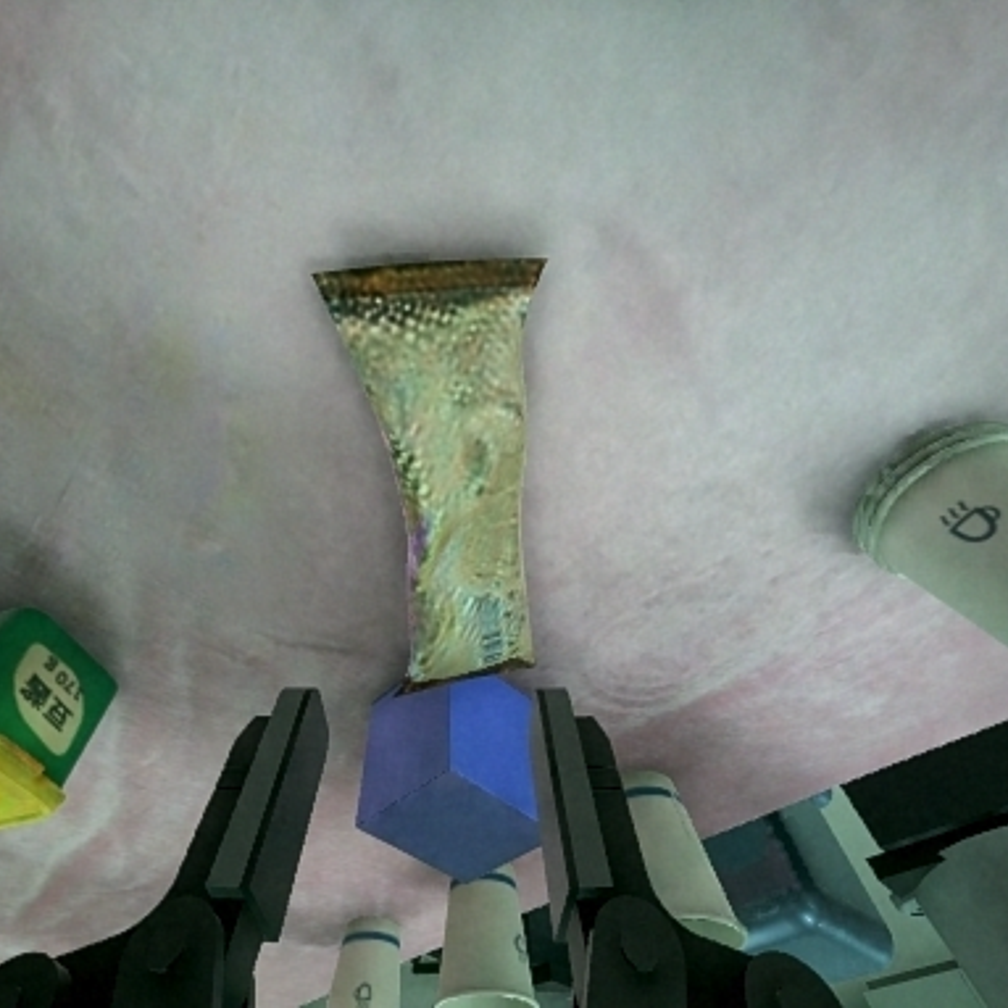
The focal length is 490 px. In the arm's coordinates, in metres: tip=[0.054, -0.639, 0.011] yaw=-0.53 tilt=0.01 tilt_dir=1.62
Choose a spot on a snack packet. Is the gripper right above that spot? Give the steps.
Snack packet: pixel (467, 619)
Where the gripper would land: (443, 506)
Error right in the image ≈ 0.009 m
Error up in the image ≈ -0.053 m
Image right, in the arm's axes = (cos(yaw), sin(yaw)) = (cos(-0.53), sin(-0.53)) = (0.863, -0.506)
Image up, in the arm's axes = (-sin(yaw), cos(yaw)) = (0.506, 0.863)
Move = error right × image right + error up × image up = 0.009 × (0.863, -0.506) + (-0.053) × (0.506, 0.863) = (-0.019, -0.050) m
Target = tip + move = (0.054, -0.639) + (-0.019, -0.050) = (0.035, -0.689) m
Distance to move = √((-0.019)² + (-0.050)²) = 0.053 m
Lined up (within 0.02 m)? 0.053 ≥ 0.02, so no
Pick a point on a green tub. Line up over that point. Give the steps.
Green tub: pixel (59, 704)
Where the gripper would land: (443, 506)
Error right in the image ≈ -0.197 m
Error up in the image ≈ -0.119 m
Image right, in the arm's axes = (cos(yaw), sin(yaw)) = (cos(-0.53), sin(-0.53)) = (0.863, -0.506)
Image up, in the arm's axes = (-sin(yaw), cos(yaw)) = (0.506, 0.863)
Move = error right × image right + error up × image up = -0.197 × (0.863, -0.506) + (-0.119) × (0.506, 0.863) = (-0.230, -0.003) m
Target = tip + move = (0.054, -0.639) + (-0.230, -0.003) = (-0.176, -0.642) m
Distance to move = √((-0.230)² + (-0.003)²) = 0.230 m
Lined up before moving (within 0.02 m)? 0.230 ≥ 0.02, so no
